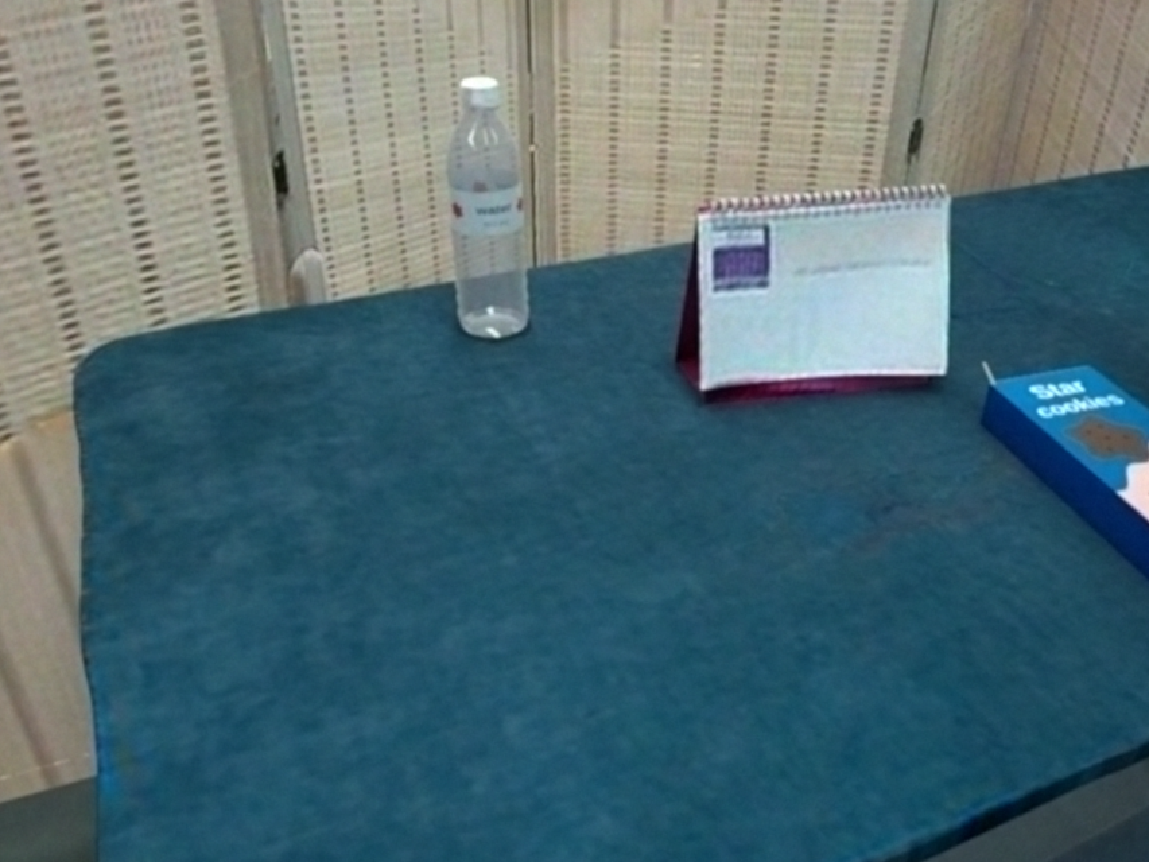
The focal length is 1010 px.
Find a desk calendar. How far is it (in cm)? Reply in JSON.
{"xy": [760, 317], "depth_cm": 81.2}
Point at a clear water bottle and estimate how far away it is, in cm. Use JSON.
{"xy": [503, 241], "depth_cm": 87.0}
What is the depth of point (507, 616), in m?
0.620
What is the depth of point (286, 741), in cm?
53.7
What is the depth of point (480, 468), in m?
0.751
